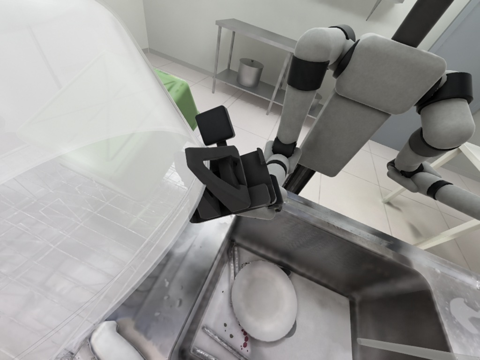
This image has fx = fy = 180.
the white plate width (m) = 0.225
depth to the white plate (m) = 0.584
